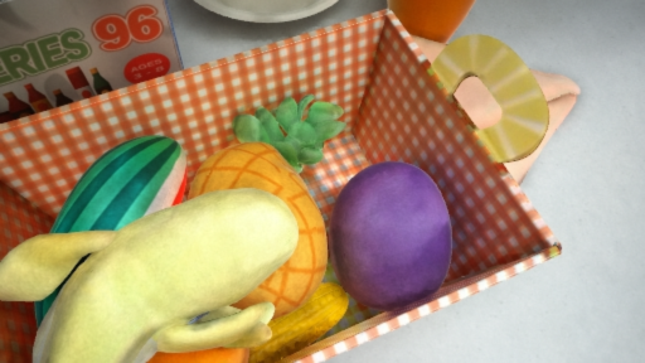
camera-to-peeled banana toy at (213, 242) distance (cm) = 22.8
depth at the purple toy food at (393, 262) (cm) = 30.0
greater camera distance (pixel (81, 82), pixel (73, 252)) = pixel (81, 82)
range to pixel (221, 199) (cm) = 23.9
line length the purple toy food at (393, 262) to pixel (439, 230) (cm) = 3.2
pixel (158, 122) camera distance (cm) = 33.6
